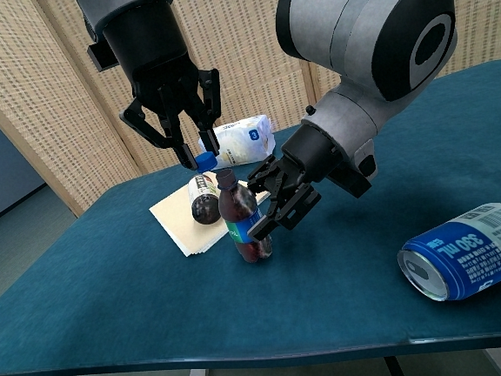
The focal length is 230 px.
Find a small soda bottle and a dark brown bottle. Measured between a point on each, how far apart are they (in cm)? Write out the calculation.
Small soda bottle: pixel (240, 211), depth ≈ 31.9 cm
Dark brown bottle: pixel (200, 183), depth ≈ 53.3 cm
Gap in the image plane ≈ 8.9 cm
Depth gap = 53.3 - 31.9 = 21.4 cm
Distance = √(gap in the image plane² + depth gap²) = √(8.9² + 21.4²) = 23.2 cm
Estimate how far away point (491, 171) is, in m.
0.353
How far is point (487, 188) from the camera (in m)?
0.331
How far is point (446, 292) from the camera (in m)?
0.215
